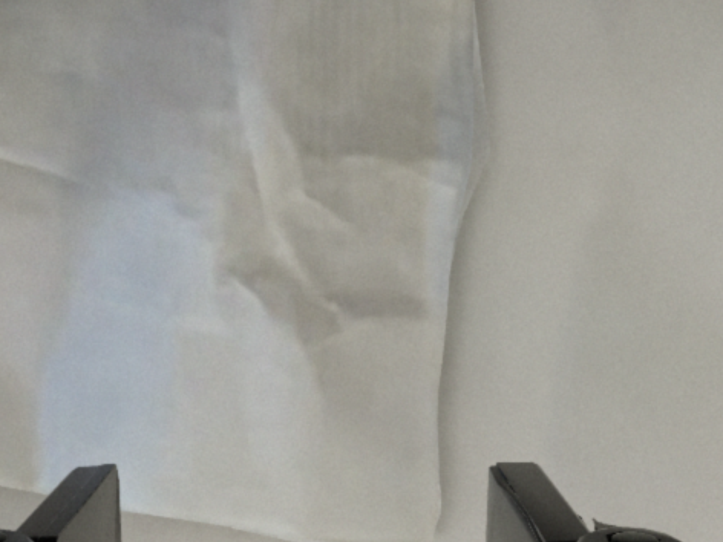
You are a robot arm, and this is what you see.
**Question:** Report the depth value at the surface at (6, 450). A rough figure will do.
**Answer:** 29 cm

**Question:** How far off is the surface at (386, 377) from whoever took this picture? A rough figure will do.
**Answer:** 29 cm

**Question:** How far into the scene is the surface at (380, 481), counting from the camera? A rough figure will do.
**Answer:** 29 cm

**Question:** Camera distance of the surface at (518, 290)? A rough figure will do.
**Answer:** 29 cm

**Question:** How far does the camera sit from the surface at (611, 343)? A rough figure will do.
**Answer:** 29 cm

